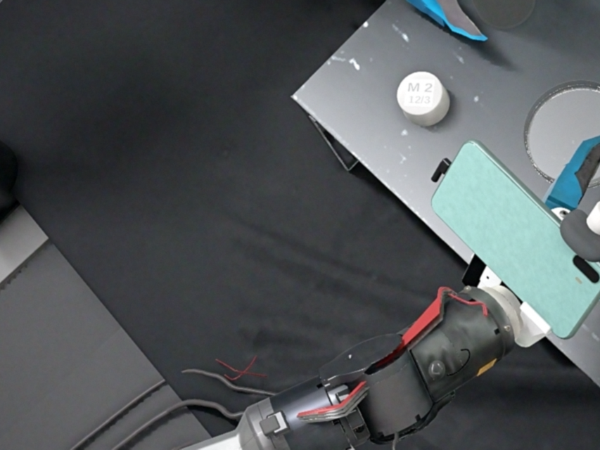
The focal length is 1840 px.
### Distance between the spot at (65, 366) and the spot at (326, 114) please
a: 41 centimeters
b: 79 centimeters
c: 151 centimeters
a

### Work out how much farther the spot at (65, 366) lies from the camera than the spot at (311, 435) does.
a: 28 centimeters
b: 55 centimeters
b

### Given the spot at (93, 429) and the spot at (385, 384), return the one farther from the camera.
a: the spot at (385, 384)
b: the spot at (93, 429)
b

